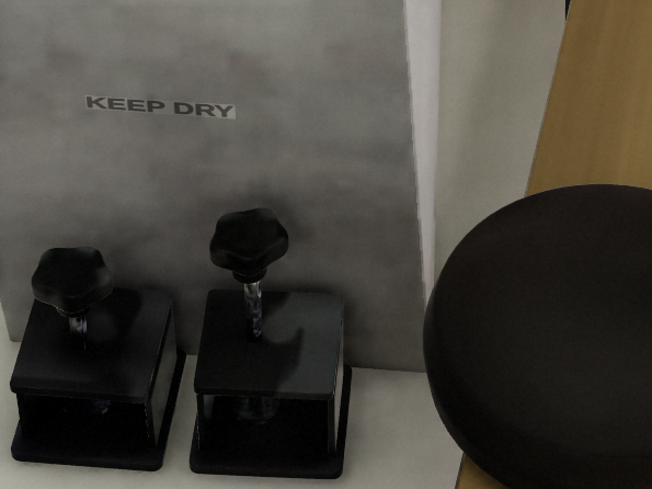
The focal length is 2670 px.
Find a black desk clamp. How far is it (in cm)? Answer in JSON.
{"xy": [252, 361], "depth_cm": 151.7}
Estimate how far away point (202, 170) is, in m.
1.495
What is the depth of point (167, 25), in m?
1.414
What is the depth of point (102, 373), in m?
1.523
